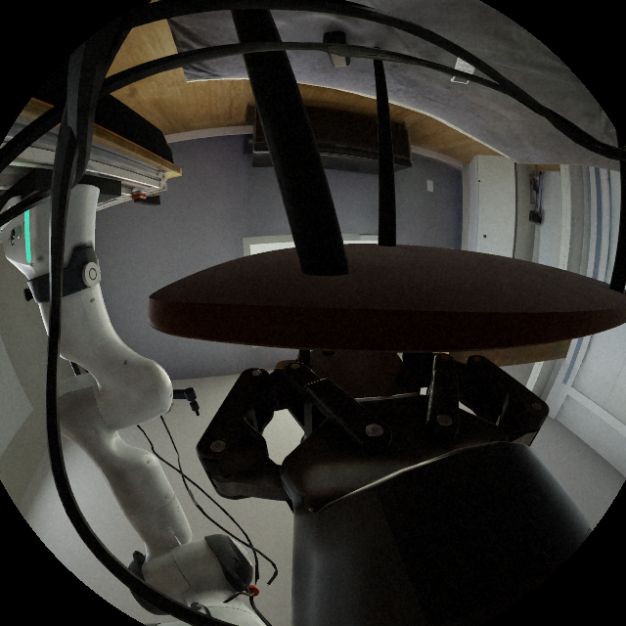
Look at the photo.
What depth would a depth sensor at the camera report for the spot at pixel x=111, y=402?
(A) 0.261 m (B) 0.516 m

A

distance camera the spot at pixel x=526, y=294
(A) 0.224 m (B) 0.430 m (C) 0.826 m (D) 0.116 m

D

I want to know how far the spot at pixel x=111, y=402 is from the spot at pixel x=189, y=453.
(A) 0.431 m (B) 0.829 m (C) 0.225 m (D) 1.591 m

D

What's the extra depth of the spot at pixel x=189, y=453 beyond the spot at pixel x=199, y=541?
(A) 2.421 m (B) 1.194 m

B

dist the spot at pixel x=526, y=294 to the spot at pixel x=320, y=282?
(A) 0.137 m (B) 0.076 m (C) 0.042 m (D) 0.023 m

A

